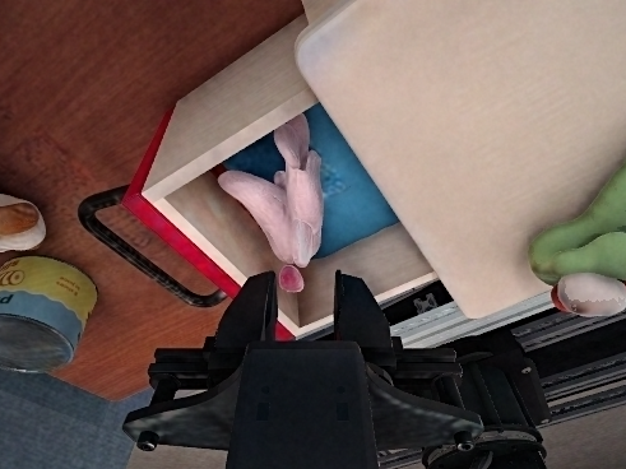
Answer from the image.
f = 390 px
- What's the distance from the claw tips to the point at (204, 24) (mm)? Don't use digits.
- one hundred thirty-one millimetres
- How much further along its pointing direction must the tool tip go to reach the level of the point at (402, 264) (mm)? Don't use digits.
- thirty-three millimetres
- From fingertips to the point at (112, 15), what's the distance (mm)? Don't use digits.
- one hundred fifty millimetres
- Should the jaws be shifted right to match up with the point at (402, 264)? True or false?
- true
